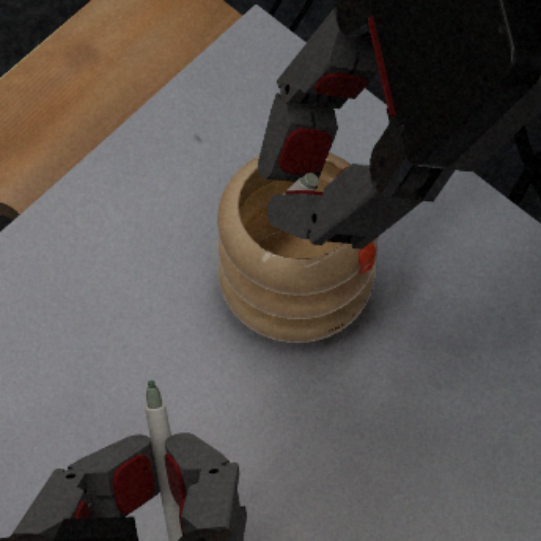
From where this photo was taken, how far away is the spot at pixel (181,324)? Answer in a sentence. By my estimate, the spot at pixel (181,324) is 6.3 feet from the camera.
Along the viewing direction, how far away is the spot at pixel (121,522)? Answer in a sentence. The spot at pixel (121,522) lies at roughly 5.1 feet from the camera.
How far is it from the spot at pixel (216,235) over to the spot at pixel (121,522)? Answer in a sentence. The segment joining the spot at pixel (216,235) and the spot at pixel (121,522) has a length of 1.3 feet.
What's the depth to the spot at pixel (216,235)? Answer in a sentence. The spot at pixel (216,235) appears at a camera distance of 6.4 feet.
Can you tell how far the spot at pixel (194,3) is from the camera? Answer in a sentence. By my estimate, the spot at pixel (194,3) is 6.8 feet from the camera.
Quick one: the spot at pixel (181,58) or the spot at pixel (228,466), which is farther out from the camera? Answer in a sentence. Between the spot at pixel (181,58) and the spot at pixel (228,466), the one that lies farther from the camera is the spot at pixel (181,58).
